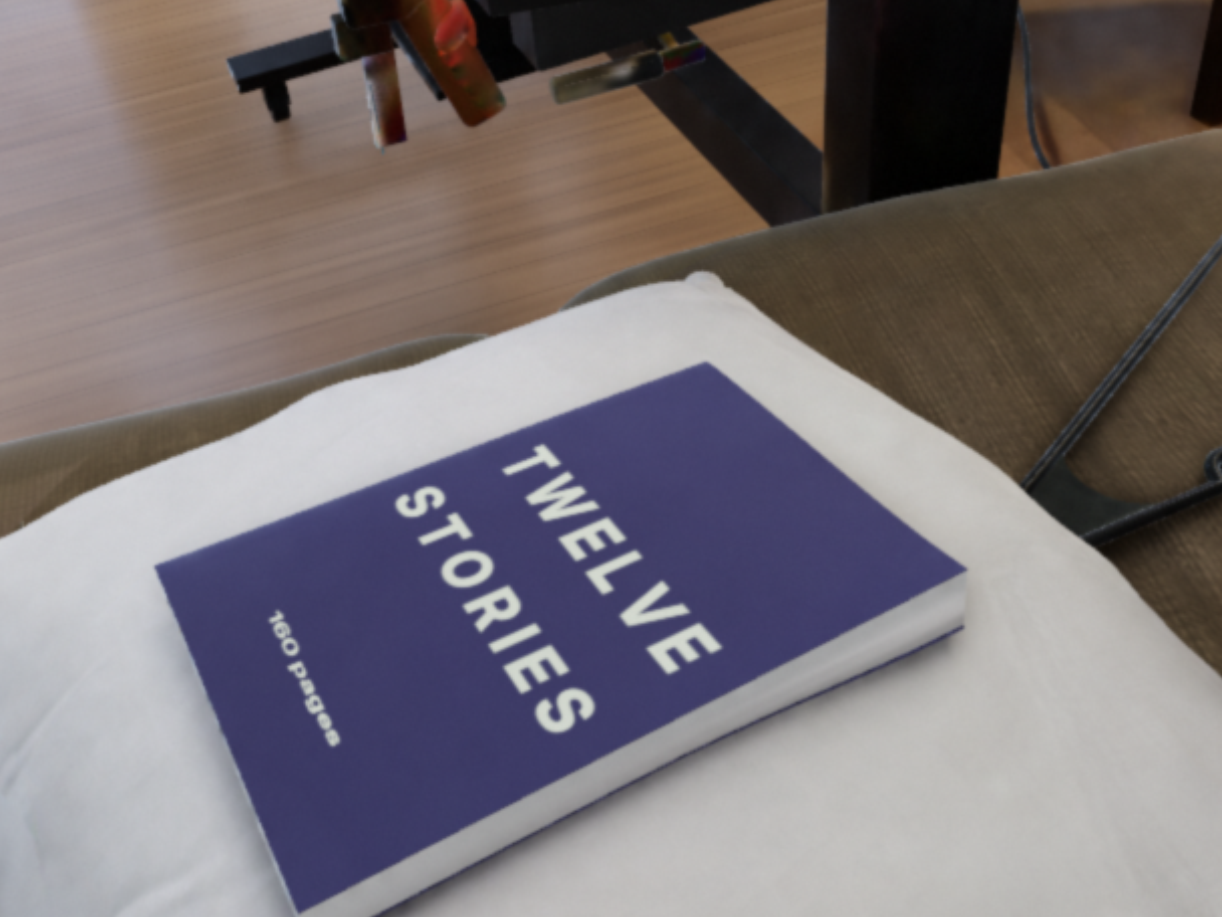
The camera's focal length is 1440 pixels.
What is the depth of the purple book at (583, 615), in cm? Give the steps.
True span ≈ 22.7 cm
Edges: (231, 759), (874, 497)
Span in pixels = √((874 − 231)² + (759 − 497)²) = 694 px
Depth = focal length × true span / span in pixels = 1440 × 22.7 / 694 = 47.1 cm
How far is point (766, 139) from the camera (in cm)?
114.4
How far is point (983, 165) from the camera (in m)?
0.942
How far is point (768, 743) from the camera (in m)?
0.436
